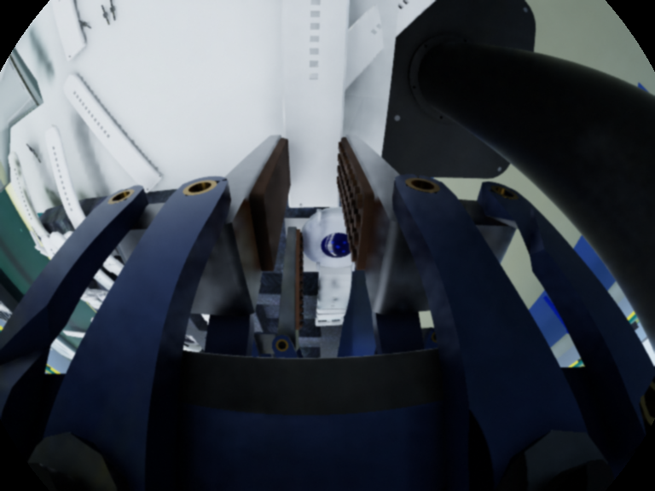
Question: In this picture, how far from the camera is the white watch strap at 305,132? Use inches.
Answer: 3.4

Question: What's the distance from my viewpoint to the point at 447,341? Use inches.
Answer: 0.7

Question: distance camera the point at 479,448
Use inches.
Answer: 0.5

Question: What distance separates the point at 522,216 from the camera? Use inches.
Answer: 1.3

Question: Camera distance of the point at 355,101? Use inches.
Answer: 5.1

